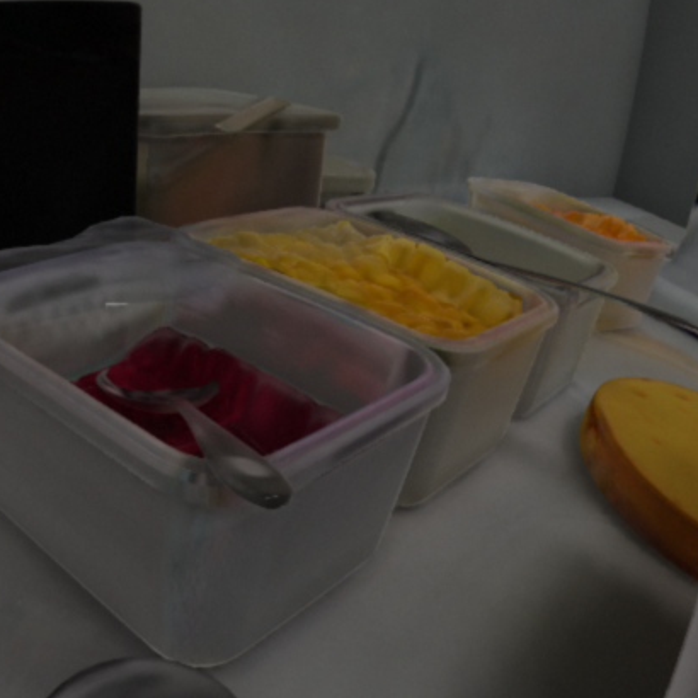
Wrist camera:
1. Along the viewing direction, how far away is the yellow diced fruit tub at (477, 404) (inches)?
It's roughly 15.2 in from the lens.
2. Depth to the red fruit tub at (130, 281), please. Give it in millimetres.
Roughly 315 mm.
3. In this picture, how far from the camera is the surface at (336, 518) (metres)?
The depth is 0.276 m.
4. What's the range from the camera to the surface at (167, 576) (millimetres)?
It's 233 mm away.
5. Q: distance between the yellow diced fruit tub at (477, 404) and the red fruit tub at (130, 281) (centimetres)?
Close to 19.0 cm.
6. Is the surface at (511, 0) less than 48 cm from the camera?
No
